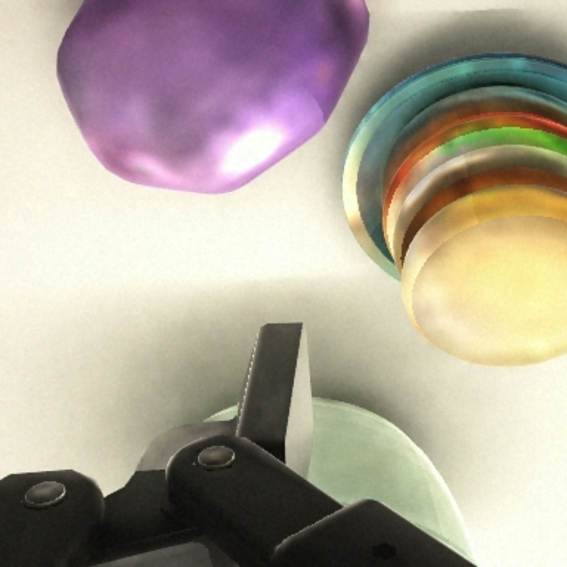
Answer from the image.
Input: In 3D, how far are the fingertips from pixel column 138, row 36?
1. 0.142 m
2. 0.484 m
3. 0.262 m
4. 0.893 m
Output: 1
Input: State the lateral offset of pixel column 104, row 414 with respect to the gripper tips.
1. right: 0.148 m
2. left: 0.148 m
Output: 2
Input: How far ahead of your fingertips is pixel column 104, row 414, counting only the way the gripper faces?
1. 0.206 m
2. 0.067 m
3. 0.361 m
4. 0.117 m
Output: 1
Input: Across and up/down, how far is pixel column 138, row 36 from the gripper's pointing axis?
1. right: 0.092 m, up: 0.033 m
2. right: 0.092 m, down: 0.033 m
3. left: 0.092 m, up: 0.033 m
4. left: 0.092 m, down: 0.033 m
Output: 3
